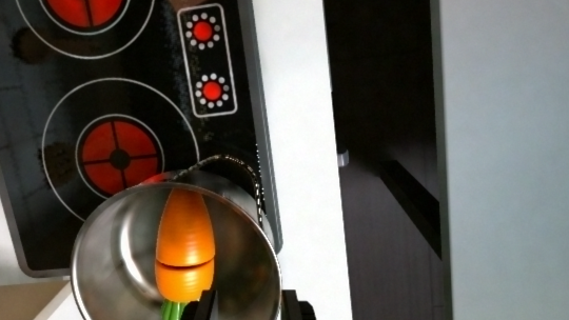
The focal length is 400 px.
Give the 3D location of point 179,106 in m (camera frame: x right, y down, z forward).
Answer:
(-0.067, -0.034, 0.250)

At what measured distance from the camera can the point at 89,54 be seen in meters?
0.241

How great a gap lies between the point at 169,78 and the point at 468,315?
14.69 inches

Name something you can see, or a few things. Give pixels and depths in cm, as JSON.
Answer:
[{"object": "orange carrot", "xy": [189, 236], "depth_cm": 23.5}]

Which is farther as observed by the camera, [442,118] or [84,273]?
[442,118]

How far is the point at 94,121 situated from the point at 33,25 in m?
0.070

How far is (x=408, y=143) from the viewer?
2.709ft

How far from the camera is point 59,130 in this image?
0.254 meters

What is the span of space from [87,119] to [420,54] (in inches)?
26.72

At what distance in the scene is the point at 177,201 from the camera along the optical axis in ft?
0.780

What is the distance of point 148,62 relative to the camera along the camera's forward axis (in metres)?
0.242

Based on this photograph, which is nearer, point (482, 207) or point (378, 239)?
point (482, 207)

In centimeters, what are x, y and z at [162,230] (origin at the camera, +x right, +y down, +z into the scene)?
(-7.4, 4.2, 23.9)

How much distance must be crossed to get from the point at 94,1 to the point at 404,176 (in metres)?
0.609

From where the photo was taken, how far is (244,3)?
234 mm

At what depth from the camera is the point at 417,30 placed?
768 millimetres

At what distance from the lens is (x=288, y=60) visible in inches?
9.69

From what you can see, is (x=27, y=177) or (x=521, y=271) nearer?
(x=27, y=177)
